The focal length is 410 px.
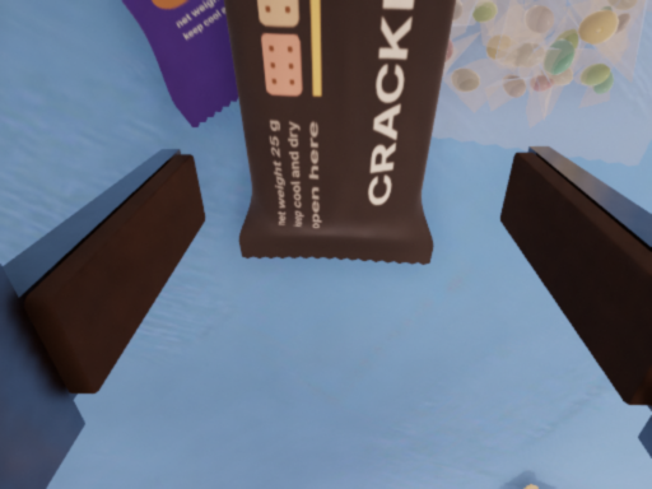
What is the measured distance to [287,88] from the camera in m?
0.077

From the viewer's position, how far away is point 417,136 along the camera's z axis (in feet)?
0.278

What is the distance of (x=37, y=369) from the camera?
0.044 m

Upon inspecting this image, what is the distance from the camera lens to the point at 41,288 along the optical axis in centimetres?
4.4

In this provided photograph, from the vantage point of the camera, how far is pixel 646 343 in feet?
0.144

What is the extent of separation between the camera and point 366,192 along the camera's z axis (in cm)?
9.1

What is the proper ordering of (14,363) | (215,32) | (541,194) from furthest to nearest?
(215,32), (541,194), (14,363)

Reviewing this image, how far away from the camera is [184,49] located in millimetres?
88

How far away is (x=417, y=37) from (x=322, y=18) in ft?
0.055

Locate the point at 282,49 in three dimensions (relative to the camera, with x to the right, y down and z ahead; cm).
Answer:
(-0.8, -3.5, 7.3)

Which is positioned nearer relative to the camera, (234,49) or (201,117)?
(234,49)

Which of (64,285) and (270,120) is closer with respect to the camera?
(64,285)

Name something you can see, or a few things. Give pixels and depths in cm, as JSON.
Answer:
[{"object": "dark brown snack packet", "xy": [311, 78], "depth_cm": 7.6}]

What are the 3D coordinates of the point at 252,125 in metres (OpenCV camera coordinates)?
(-0.015, -0.025, 0.085)

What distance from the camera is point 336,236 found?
0.113 metres

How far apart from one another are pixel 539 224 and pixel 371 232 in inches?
1.76
